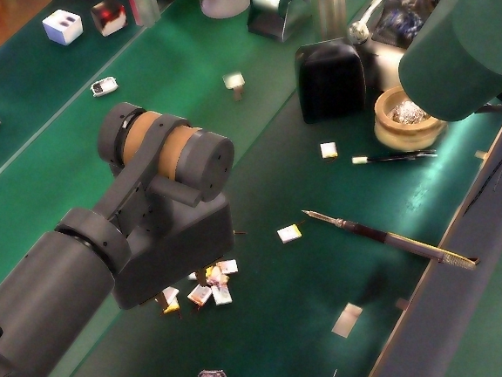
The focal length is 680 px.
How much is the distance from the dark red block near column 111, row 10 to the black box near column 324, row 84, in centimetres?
50.9 cm

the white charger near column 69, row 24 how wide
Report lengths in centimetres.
7.7 cm

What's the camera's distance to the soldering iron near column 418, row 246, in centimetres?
87.2 cm

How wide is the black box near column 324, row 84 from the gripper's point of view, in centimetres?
10.0 cm

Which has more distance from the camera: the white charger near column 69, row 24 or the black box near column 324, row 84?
the white charger

